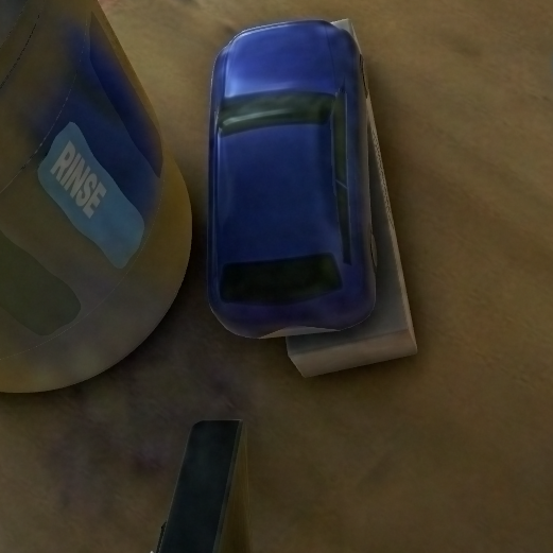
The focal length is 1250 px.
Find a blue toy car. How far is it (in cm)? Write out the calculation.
Position in the image: (269, 173)
Edges: (208, 178), (369, 178)
Span in pixels = 369 − 208 = 161 px
True span ≈ 3.2 cm
Depth = focal length × true span / span in pixels = 1250 × 3.2 / 161 = 24.8 cm
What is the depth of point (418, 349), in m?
0.257
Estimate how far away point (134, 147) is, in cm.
22.6
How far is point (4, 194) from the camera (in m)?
0.192
